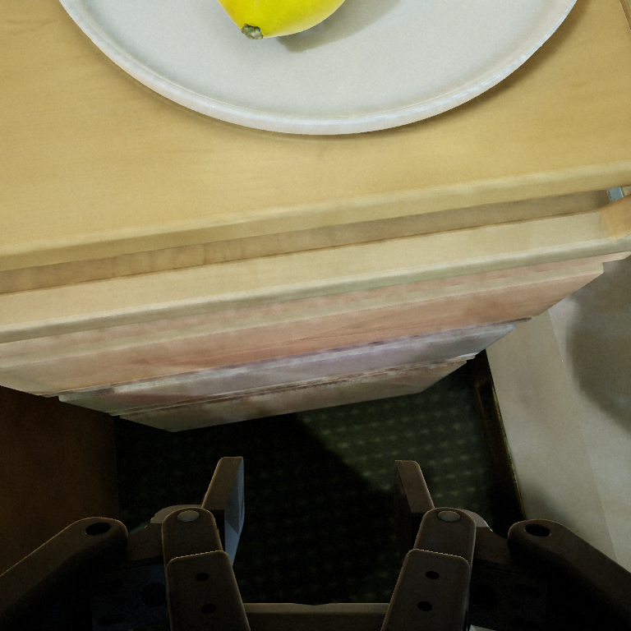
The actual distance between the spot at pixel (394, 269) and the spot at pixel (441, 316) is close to 5.2in.
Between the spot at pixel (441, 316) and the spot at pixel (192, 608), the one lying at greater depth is the spot at pixel (441, 316).
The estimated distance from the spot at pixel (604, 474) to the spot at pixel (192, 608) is 23.1in.
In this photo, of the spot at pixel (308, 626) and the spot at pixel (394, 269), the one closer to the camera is the spot at pixel (308, 626).
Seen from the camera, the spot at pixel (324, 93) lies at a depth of 9.7in.
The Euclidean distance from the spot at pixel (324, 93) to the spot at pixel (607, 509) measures 21.0in.
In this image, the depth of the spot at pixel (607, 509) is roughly 22.8in.
